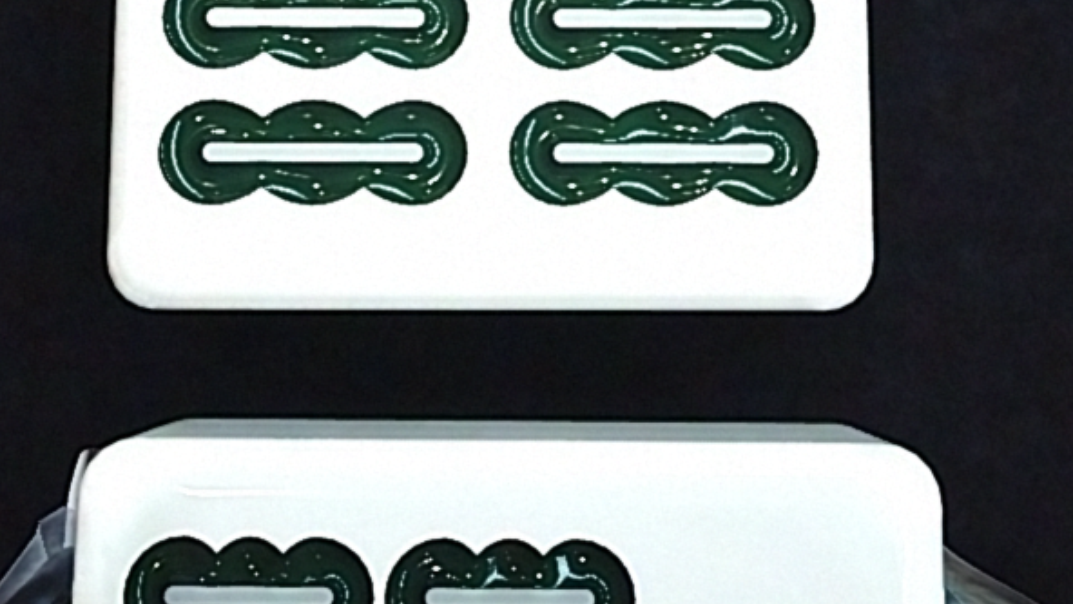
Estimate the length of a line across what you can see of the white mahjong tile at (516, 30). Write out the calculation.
Real size ~ 4.3 cm
Edge pixels: (114, 30), (867, 30)
Size in the image = 867 - 114 = 753 px
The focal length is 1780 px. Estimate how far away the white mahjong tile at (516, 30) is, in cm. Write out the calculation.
Distance from the camera = focal length * real size / size in the image = 1780 * 4.3 / 753 = 10.2 cm
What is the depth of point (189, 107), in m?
0.102
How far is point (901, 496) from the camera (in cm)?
8.9
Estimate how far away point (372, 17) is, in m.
0.103
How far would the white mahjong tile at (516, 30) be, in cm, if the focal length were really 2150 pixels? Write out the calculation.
Distance from the camera = focal length * real size / size in the image = 2150 * 4.3 / 753 = 12.3 cm
